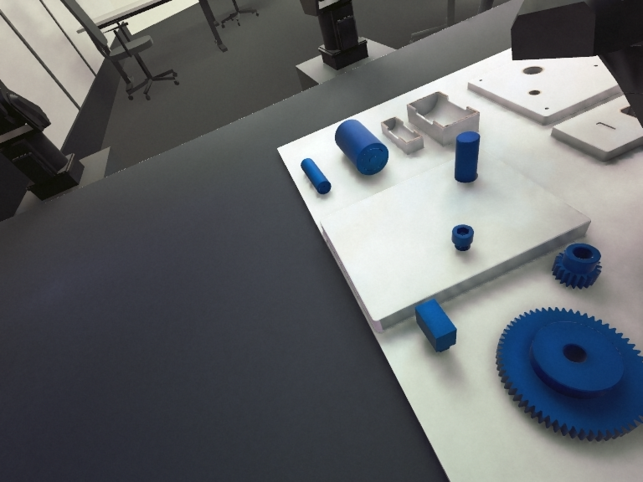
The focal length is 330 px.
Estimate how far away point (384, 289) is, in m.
0.21
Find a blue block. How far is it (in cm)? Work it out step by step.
Position in the image: (434, 328)
Endpoints: (422, 303), (450, 346)
Apparent span = √((450 − 422)² + (346 − 303)²) = 51 px
Actual span ≈ 2.7 cm
Depth = focal length × actual span / apparent span = 330 × 2.7 / 51 = 17.5 cm
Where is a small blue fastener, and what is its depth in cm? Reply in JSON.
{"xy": [462, 243], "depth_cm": 20.5}
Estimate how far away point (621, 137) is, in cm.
25.1
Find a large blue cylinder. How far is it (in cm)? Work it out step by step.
Position in the image: (356, 150)
Endpoints: (349, 159), (373, 134)
Apparent span = √((373 − 349)² + (159 − 134)²) = 35 px
Actual span ≈ 3.1 cm
Depth = focal length × actual span / apparent span = 330 × 3.1 / 35 = 29.2 cm
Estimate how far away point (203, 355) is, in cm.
23.5
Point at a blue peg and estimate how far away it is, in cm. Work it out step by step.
Position in the image: (470, 162)
Endpoints: (463, 183), (468, 131)
Apparent span = √((468 − 463)² + (183 − 131)²) = 52 px
Actual span ≈ 3.8 cm
Depth = focal length × actual span / apparent span = 330 × 3.8 / 52 = 24.1 cm
